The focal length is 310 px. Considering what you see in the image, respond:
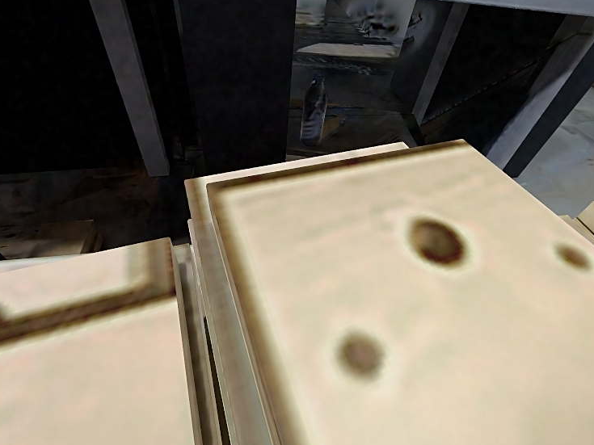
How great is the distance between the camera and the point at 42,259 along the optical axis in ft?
0.50

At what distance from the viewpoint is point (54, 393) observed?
7.8 centimetres

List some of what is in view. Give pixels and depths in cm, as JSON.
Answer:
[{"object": "plastic bottle", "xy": [316, 119], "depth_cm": 86.5}]

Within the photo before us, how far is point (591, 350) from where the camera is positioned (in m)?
0.06

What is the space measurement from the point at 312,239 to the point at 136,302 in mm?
54

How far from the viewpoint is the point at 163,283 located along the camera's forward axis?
96 millimetres

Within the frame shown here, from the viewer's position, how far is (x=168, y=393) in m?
0.08

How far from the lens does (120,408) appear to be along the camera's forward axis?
0.08m

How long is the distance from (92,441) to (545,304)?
0.10 metres

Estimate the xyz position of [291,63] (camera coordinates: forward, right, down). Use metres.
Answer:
(0.434, -0.001, -0.234)

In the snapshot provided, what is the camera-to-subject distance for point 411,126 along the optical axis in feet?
3.51

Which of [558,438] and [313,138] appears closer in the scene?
[558,438]

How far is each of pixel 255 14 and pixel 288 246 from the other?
16.28 inches

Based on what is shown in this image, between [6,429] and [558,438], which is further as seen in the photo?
[6,429]

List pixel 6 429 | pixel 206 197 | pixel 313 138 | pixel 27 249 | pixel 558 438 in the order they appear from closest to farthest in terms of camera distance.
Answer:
1. pixel 558 438
2. pixel 6 429
3. pixel 206 197
4. pixel 313 138
5. pixel 27 249

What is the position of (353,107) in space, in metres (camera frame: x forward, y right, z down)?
(1.120, 0.232, -0.442)

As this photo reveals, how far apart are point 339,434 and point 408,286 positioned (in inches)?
1.17

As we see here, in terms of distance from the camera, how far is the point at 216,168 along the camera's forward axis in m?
0.56
